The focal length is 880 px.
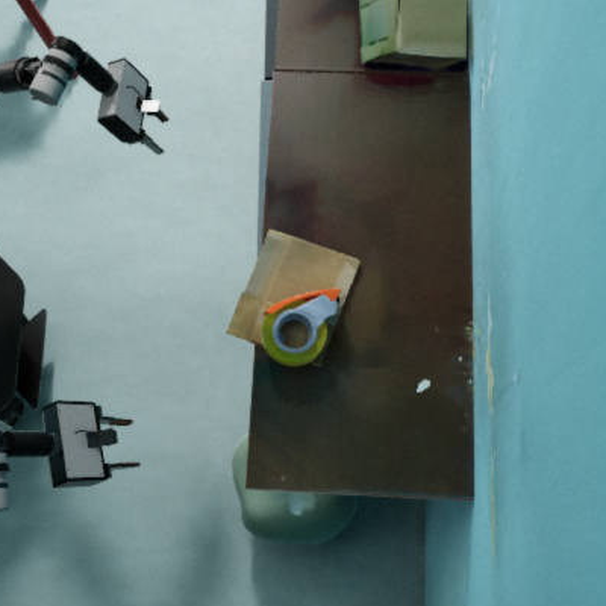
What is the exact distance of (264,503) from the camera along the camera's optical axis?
201.0 cm

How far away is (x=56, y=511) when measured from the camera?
2334mm

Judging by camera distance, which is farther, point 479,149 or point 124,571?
point 124,571

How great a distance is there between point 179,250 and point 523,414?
1527mm

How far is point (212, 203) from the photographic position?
2611 mm

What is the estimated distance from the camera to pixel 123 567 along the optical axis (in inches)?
90.02

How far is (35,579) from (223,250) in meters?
1.02

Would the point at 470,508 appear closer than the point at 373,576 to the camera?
Yes

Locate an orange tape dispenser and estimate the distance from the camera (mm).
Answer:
[329,299], 1632 mm

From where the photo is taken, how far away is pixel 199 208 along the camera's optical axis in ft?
8.55

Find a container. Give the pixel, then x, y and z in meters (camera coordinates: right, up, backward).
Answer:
(388, 31), at (0.178, 0.565, -1.836)

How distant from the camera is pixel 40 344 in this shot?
2.34 m

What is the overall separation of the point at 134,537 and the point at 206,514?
0.650 feet

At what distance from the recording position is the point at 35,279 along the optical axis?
254.2 cm

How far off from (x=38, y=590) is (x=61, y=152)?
49.74 inches

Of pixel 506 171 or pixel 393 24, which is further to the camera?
pixel 393 24

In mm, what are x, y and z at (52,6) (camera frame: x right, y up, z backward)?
(-803, 948, -2836)

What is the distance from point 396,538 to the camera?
90.61 inches

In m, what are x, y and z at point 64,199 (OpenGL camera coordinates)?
(-0.708, 0.308, -2.622)
